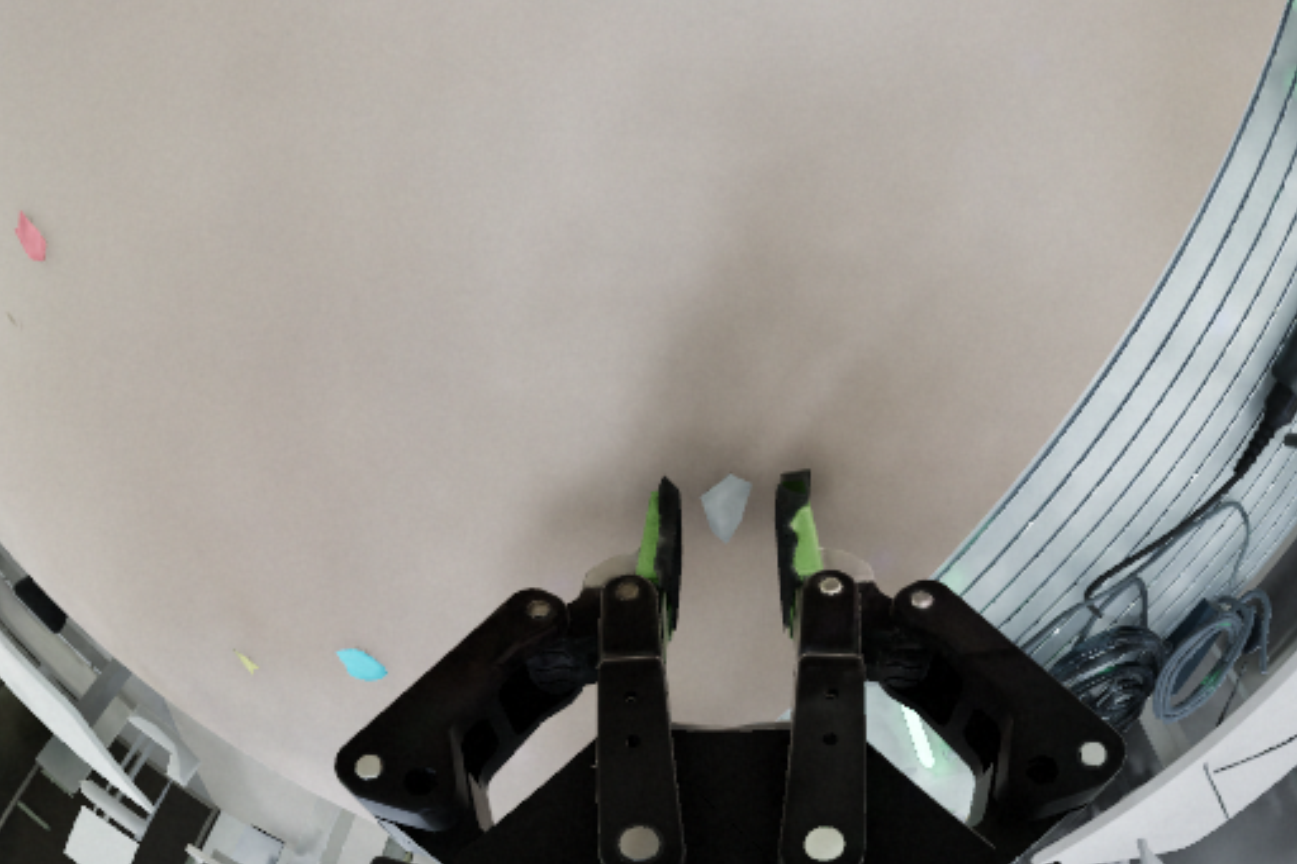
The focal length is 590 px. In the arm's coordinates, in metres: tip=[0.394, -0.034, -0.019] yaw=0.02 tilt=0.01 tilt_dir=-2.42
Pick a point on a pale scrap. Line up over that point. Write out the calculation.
Pale scrap: pixel (730, 497)
Going straight down, the gripper lands at: (727, 500)
Error right in the picture ≈ 0.001 m
Error up in the picture ≈ 0.001 m
Picture right, in the arm's axes = (cos(yaw), sin(yaw)) = (cos(0.02), sin(0.02)) = (1.000, 0.020)
Picture up, in the arm's axes = (-sin(yaw), cos(yaw)) = (-0.020, 1.000)
Move = error right · picture right + error up · picture up = 0.001 · (1.000, 0.020) + 0.001 · (-0.020, 1.000) = (0.001, 0.001) m
New position = tip + move = (0.394, -0.034) + (0.001, 0.001) = (0.395, -0.033) m
Distance to move = √(0.001² + 0.001²) = 0.001 m
Already lined up (within 0.02 m)? 0.001 < 0.02, so yes
